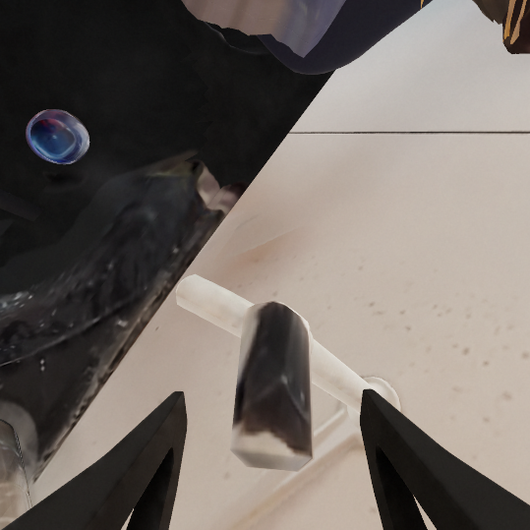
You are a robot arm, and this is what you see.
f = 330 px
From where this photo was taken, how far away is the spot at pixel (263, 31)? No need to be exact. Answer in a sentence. From where the picture was taken, the spot at pixel (263, 31) is about 21 cm away.
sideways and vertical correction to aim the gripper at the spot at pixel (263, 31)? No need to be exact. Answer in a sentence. The planar move that aligns the end effector with the spot at pixel (263, 31) is 0 cm to the left and 14 cm up.
